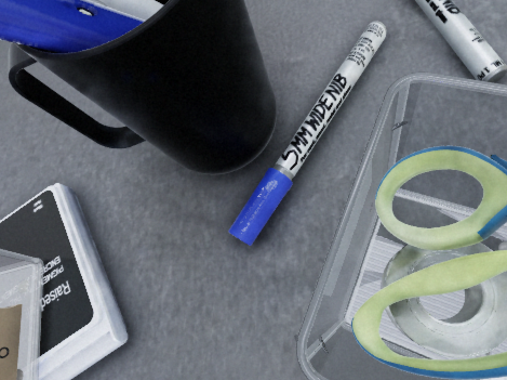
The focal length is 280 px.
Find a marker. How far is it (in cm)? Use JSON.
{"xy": [306, 134], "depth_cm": 16.5}
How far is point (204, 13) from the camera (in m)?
0.092
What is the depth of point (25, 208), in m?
0.191
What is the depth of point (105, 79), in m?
0.094
